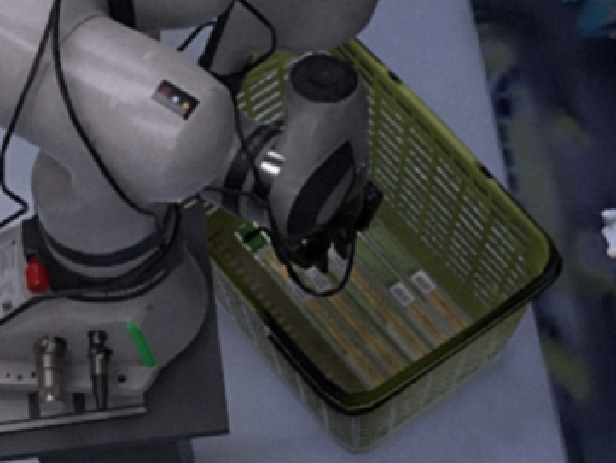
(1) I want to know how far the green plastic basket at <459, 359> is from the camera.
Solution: ~1.98 meters
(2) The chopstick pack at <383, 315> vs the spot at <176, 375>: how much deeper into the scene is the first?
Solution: ~0.50 meters
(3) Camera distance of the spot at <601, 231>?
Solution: ~2.07 meters
